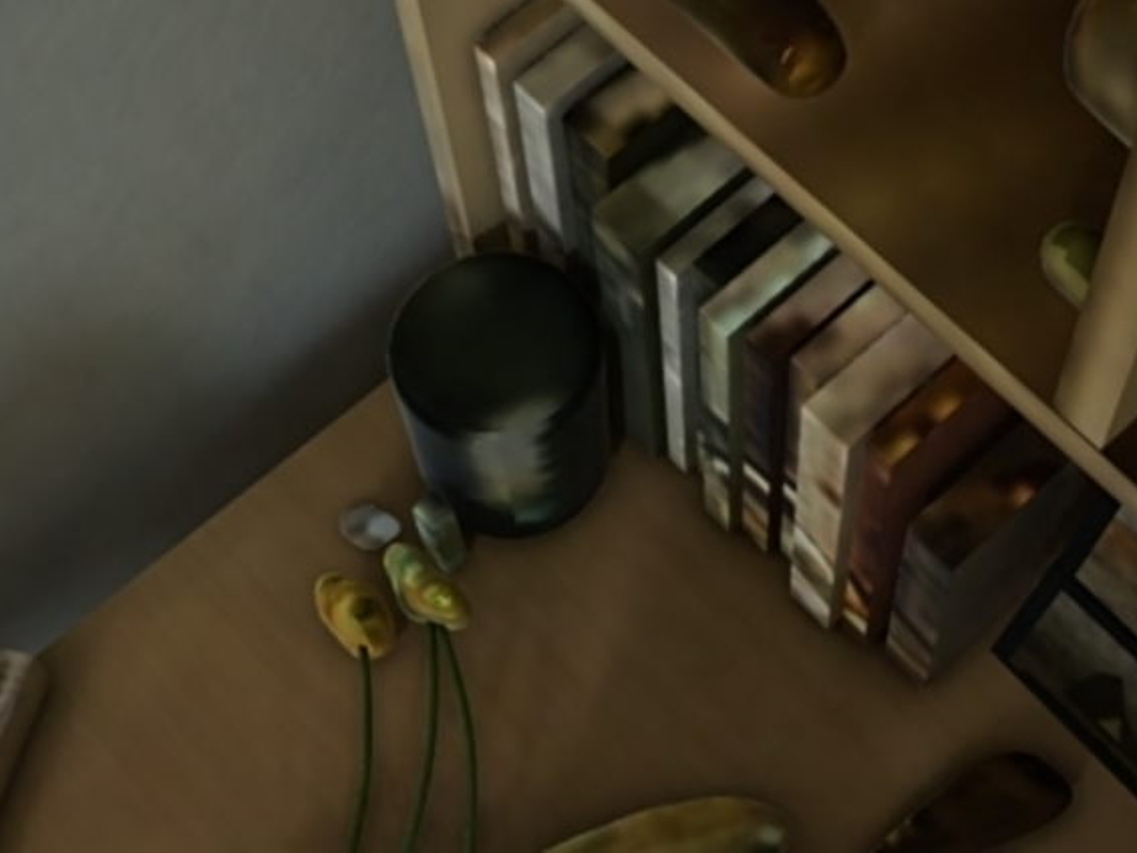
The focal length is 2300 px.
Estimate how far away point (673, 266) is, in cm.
108.9
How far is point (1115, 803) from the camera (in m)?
1.211
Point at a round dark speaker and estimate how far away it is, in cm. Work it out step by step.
Pixel: (483, 399)
Edge pixels: (406, 424), (605, 364)
Span in the image = √((605 − 406)² + (424 − 364)²) = 208 px
True span ≈ 10.8 cm
Distance from the camera = focal length × true span / span in the image = 2300 × 10.8 / 208 = 119.4 cm
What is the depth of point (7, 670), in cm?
123.9
